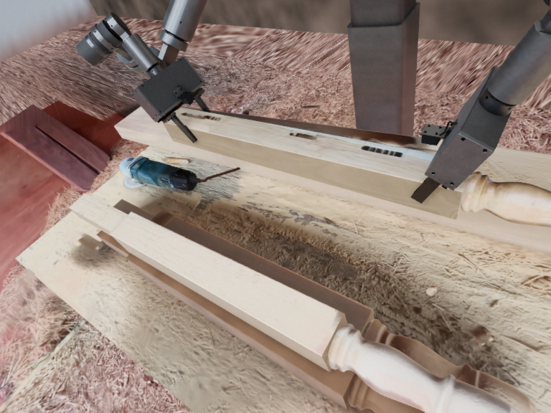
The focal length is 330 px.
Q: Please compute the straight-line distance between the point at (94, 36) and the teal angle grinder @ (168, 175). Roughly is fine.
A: 37 centimeters
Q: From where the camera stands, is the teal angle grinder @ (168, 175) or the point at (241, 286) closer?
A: the point at (241, 286)
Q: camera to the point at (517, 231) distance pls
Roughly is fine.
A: 59 centimeters
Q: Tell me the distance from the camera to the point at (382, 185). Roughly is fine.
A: 58 centimeters
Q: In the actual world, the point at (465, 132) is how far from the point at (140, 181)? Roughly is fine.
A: 89 centimeters
